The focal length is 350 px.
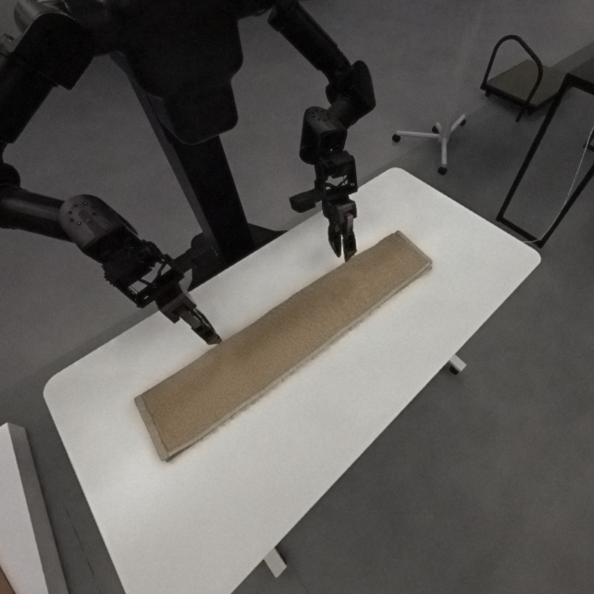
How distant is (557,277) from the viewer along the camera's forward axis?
5.698ft

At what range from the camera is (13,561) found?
1.375m

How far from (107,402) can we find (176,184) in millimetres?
1975

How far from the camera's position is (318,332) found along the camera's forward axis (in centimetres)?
87.0

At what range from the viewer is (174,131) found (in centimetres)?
93.6

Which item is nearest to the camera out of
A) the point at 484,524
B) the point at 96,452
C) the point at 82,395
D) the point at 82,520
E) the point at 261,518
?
the point at 261,518

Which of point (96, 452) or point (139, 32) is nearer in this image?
point (139, 32)

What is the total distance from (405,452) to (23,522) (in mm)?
1369

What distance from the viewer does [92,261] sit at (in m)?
2.205

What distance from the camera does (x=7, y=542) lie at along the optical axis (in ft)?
4.617

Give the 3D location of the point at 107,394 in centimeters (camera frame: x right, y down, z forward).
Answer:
(-39.7, 20.9, 88.0)

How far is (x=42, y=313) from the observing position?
2.044 metres

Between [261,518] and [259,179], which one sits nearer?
[261,518]

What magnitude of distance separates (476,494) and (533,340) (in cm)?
78.5

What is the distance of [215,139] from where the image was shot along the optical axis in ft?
3.812

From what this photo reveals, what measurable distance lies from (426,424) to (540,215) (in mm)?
1611

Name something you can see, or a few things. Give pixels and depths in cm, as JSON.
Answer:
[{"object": "long brown towel strip", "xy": [184, 419], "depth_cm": 80.7}]

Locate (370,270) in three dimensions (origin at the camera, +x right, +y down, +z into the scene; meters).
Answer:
(0.225, -0.080, 0.949)
